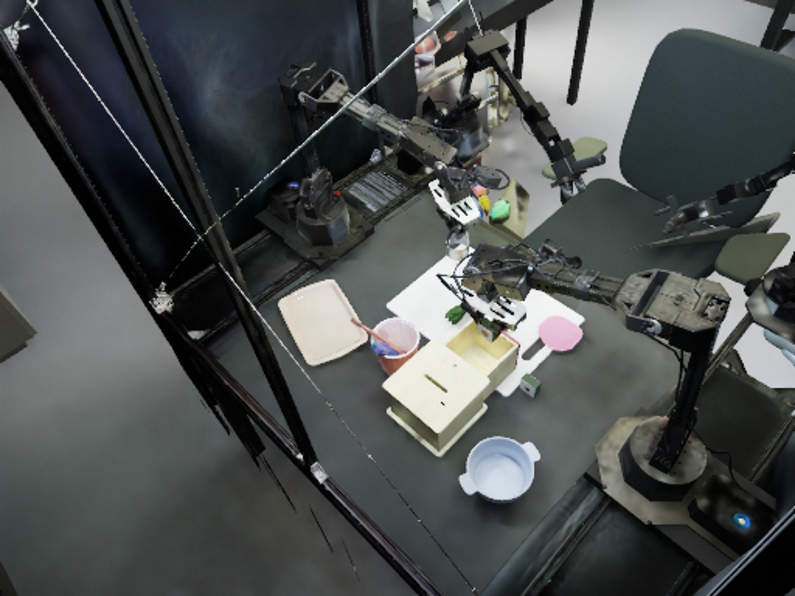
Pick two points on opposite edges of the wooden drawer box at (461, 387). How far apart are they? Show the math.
Physical size ≈ 18.5 cm
Edge pixels: (422, 347), (485, 411)
Apparent size = sqrt((485 - 422)^2 + (411 - 347)^2) = 90 px
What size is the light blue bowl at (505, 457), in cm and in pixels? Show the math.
Physical size ≈ 12.4 cm
Edge pixels: (467, 458), (532, 479)
Apparent size = sqrt((532 - 467)^2 + (479 - 458)^2) = 68 px
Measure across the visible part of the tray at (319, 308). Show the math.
Physical size ≈ 15.3 cm
Edge pixels: (293, 336), (351, 307)
Apparent size = sqrt((351 - 293)^2 + (336 - 307)^2) = 65 px
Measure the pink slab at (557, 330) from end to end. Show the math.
Physical size ≈ 8.8 cm
Edge pixels: (546, 319), (574, 347)
Apparent size = sqrt((574 - 546)^2 + (347 - 319)^2) = 40 px
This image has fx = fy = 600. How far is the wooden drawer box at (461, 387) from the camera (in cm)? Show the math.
Distance from the camera = focal length * physical size / apparent size = 600 * 18.5 / 90 = 123.3 cm
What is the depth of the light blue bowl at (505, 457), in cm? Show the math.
Distance from the camera = focal length * physical size / apparent size = 600 * 12.4 / 68 = 109.4 cm
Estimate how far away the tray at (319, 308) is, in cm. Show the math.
Distance from the camera = focal length * physical size / apparent size = 600 * 15.3 / 65 = 141.2 cm
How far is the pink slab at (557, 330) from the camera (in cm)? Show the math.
Distance from the camera = focal length * physical size / apparent size = 600 * 8.8 / 40 = 132.0 cm
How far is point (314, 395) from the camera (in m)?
1.29
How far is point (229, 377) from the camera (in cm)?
131.6
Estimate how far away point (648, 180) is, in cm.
183.9
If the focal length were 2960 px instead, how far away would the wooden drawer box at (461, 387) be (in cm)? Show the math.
Distance from the camera = focal length * physical size / apparent size = 2960 * 18.5 / 90 = 608.4 cm
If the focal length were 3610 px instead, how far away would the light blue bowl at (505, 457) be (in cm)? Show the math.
Distance from the camera = focal length * physical size / apparent size = 3610 * 12.4 / 68 = 658.3 cm
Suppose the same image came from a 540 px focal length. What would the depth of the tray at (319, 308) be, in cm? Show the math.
Distance from the camera = focal length * physical size / apparent size = 540 * 15.3 / 65 = 127.1 cm
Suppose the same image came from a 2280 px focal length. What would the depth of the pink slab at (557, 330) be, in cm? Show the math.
Distance from the camera = focal length * physical size / apparent size = 2280 * 8.8 / 40 = 501.6 cm
